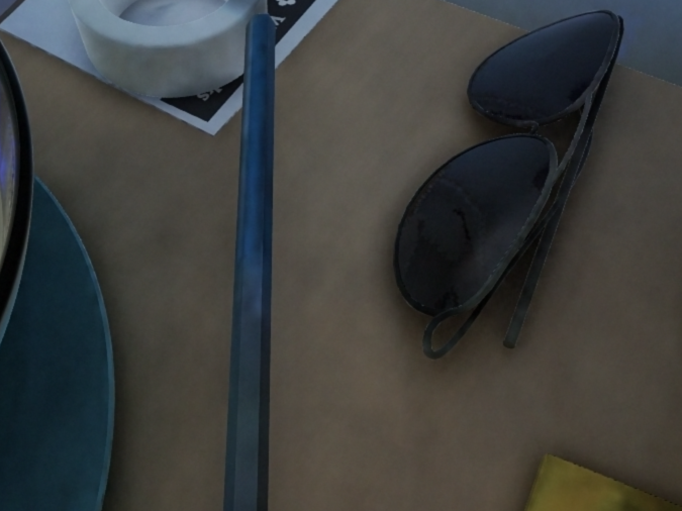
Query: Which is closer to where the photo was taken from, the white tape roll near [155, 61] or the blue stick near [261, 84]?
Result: the blue stick
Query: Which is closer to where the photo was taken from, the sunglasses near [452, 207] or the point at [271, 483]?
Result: the point at [271, 483]
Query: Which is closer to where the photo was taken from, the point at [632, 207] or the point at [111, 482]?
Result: the point at [111, 482]
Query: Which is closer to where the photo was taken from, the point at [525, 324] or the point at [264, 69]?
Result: the point at [264, 69]
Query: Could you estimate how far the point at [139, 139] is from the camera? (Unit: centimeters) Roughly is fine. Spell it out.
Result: twenty-three centimetres
